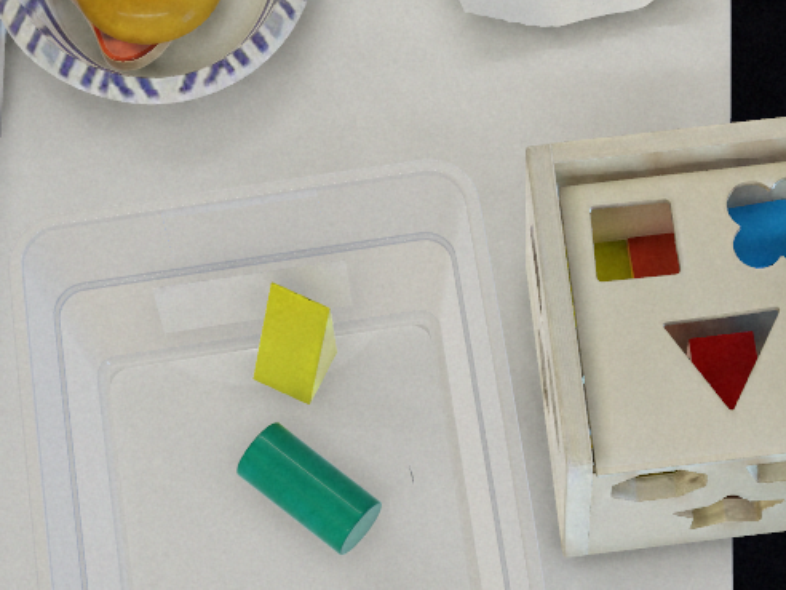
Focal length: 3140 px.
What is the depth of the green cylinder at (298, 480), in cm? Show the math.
Actual span: about 6.5 cm
Edges: (250, 443), (367, 533)
Apparent span = sqrt((367 - 250)^2 + (533 - 443)^2) = 148 px
Distance from the camera = focal length * actual span / apparent span = 3140 * 6.5 / 148 = 137.9 cm
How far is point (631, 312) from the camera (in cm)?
129.6
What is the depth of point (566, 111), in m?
1.470
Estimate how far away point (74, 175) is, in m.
1.454
